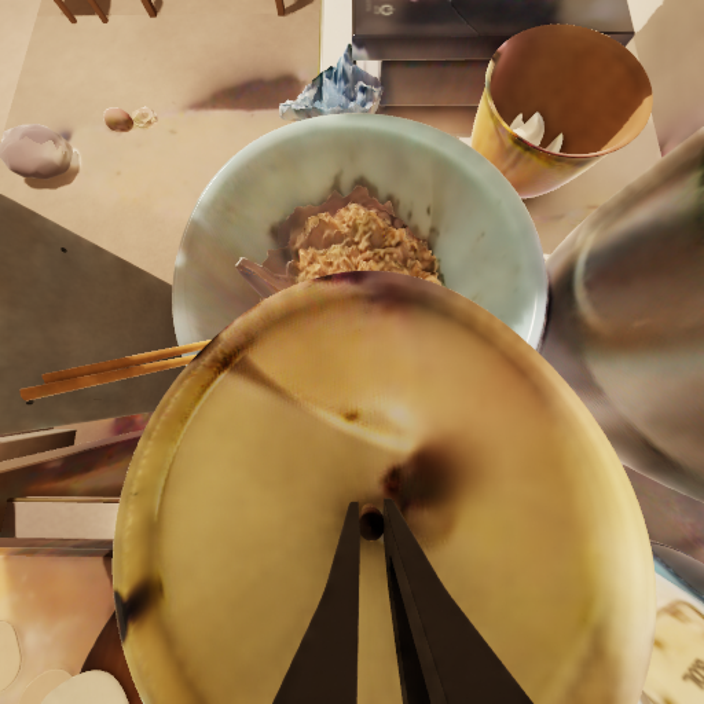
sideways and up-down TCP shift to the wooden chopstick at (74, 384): left by 18.3 cm; up by 2.5 cm
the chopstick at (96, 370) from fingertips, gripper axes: left by 18.1 cm; up by 3.0 cm; forward by 7.4 cm
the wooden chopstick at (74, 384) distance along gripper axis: 6.2 cm
